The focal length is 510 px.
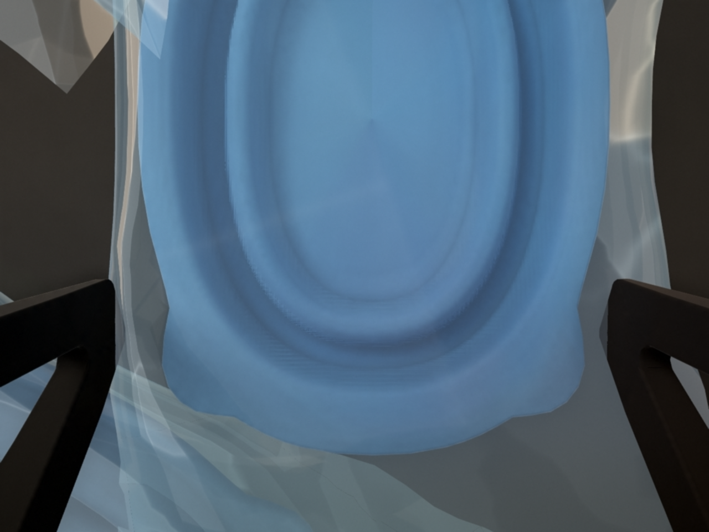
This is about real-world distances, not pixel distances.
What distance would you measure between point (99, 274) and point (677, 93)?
0.464 ft

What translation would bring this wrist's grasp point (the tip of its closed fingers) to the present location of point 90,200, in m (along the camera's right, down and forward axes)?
(-0.063, -0.024, 0.014)

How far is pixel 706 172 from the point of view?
0.120 m

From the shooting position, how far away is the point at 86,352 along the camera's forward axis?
0.304ft

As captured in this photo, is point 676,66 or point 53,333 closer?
point 53,333

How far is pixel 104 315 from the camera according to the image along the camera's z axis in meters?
0.099

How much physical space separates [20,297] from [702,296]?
15.9cm

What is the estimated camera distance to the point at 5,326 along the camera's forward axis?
0.235 ft

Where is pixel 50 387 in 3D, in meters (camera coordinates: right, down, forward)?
(-0.054, 0.021, 0.090)

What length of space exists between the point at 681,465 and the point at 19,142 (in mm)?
149

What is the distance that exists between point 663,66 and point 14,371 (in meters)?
0.143

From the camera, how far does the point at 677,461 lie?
83mm

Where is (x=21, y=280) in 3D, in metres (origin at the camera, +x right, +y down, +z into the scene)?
(-0.078, 0.003, 0.119)

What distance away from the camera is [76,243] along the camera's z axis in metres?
0.119

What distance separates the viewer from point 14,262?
11.9 cm

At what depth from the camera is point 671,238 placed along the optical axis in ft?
0.393

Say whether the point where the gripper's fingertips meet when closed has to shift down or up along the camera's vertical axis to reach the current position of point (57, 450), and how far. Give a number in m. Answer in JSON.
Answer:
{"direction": "down", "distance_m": 0.022}

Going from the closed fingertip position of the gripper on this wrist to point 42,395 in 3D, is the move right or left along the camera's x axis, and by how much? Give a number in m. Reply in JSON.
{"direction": "left", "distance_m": 0.056}

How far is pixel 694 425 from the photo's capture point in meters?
0.086

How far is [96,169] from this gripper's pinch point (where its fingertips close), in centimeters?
7.1

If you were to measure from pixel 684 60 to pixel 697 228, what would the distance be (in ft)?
0.129

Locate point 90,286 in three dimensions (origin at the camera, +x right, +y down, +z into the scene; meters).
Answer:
(-0.048, 0.004, 0.093)

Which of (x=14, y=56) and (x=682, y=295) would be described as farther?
(x=14, y=56)
